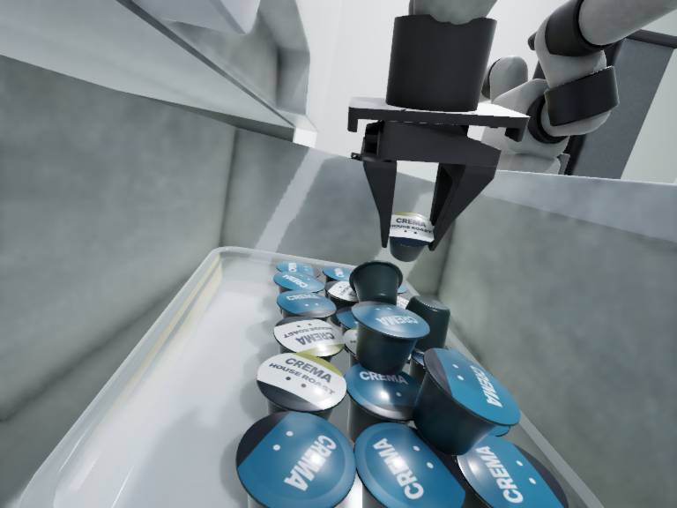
Tell me the distance from the camera to the blue capsule @ x=278, y=443. Tell me briefly. -> Maybe 11.2cm.
Who is nearer to the camera, the point at x=604, y=302 or the point at x=507, y=167? Tell me briefly. -> the point at x=604, y=302
Tell me how far it is between the point at x=52, y=347 and the blue capsule @ x=278, y=443. Tell me briefly. -> ~12.2cm
Determine whether the point at x=615, y=92 is located at a distance greater than 94cm from the camera. True or false? -> false
Which of the point at x=563, y=196 and the point at x=52, y=347 is at the front, depth-wise? Answer in a sentence. -> The point at x=52, y=347 is nearer the lens.
Which is nearer in depth, the point at x=323, y=270 or the point at x=481, y=396? Tell me briefly. -> The point at x=481, y=396, I think.
